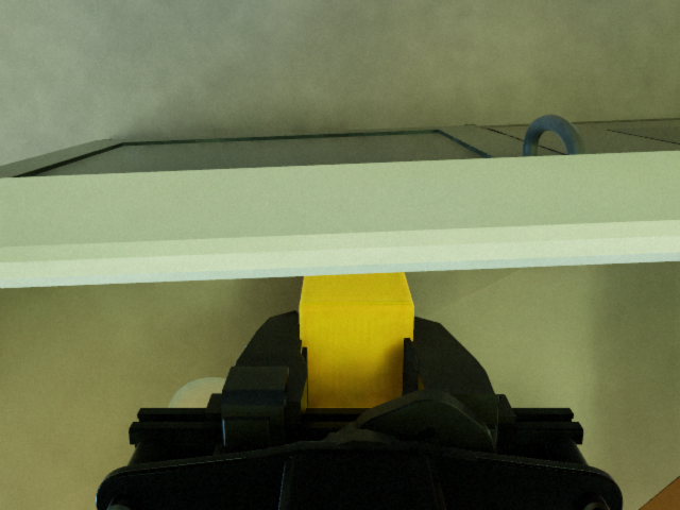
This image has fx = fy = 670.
Seen from the camera, the spot at (316,135) lies at a depth of 0.57 metres.
The spot at (490,38) has a depth from the camera of 0.63 metres.
The range from the camera to the spot at (325,461) is 0.12 metres.
The spot at (137,485) is at a depth of 0.13 metres.
